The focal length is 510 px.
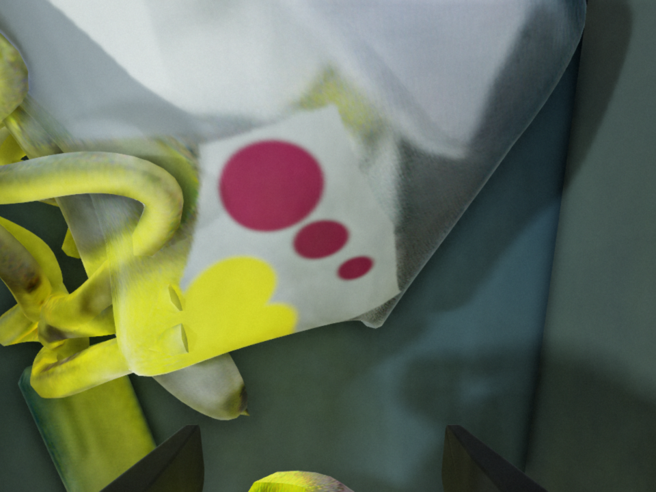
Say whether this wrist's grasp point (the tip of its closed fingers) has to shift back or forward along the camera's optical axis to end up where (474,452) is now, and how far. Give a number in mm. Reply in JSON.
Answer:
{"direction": "back", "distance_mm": 19}

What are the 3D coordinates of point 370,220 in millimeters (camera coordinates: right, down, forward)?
(9, -5, 110)

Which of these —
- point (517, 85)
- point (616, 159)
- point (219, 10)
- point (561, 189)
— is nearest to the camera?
point (219, 10)

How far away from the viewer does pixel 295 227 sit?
0.10m

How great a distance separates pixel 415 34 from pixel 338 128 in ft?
0.07

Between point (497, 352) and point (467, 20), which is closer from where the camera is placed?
point (467, 20)

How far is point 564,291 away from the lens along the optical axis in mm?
154

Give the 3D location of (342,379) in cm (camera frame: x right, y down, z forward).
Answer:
(0.4, 4.1, 15.6)

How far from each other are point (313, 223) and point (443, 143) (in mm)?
32

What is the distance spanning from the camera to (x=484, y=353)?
0.16 metres

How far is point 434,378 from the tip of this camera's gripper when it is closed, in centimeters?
6.2

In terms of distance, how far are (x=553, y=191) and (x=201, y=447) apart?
123mm

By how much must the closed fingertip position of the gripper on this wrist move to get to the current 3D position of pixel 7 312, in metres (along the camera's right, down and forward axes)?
(-0.078, -0.027, 0.015)

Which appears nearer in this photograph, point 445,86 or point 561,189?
point 445,86

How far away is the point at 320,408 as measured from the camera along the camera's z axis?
0.16 metres

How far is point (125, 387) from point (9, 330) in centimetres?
3.5

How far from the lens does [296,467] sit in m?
0.16

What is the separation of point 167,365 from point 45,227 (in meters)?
0.07

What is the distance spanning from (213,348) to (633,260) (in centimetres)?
10.1

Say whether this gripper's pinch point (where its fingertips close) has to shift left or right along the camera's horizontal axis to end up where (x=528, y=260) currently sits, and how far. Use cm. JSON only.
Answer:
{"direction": "right", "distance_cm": 6.3}

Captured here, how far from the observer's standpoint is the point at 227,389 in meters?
0.11

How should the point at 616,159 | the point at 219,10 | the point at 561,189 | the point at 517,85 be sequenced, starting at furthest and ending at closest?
the point at 561,189, the point at 616,159, the point at 517,85, the point at 219,10

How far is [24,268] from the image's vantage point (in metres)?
0.10

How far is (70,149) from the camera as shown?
9.2 cm

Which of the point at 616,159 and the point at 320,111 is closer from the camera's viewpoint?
the point at 320,111

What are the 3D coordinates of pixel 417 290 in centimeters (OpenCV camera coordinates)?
(2.7, 1.3, 15.6)

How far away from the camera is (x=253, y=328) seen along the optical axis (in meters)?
0.10
